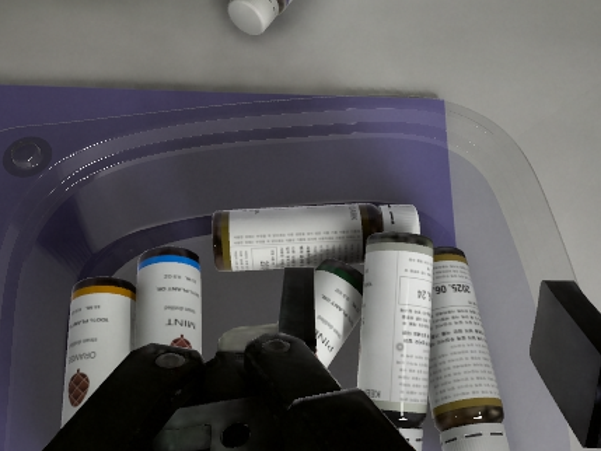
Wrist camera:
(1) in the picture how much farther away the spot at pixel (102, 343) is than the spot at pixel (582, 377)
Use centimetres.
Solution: 9.3 centimetres
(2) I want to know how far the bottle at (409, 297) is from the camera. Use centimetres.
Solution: 22.9 centimetres
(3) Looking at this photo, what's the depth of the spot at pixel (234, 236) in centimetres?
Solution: 25.4 centimetres
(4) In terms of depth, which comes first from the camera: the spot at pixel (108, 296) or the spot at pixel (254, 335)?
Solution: the spot at pixel (254, 335)
